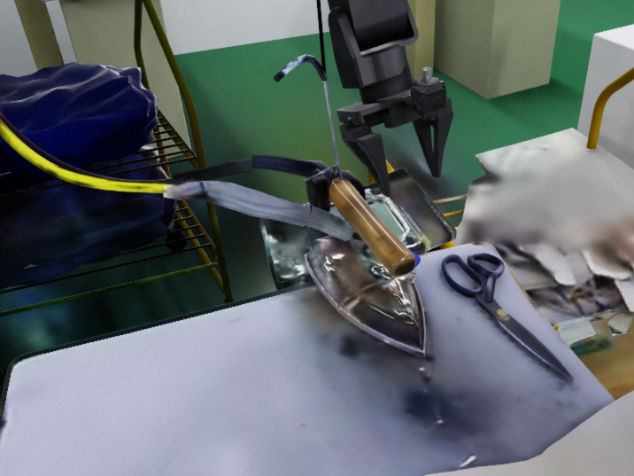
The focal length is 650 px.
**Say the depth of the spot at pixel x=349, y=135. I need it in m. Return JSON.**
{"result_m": 0.680}

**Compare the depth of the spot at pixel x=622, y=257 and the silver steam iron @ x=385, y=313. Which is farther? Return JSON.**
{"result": "spot at pixel x=622, y=257"}

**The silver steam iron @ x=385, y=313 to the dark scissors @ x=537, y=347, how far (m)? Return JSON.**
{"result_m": 0.167}

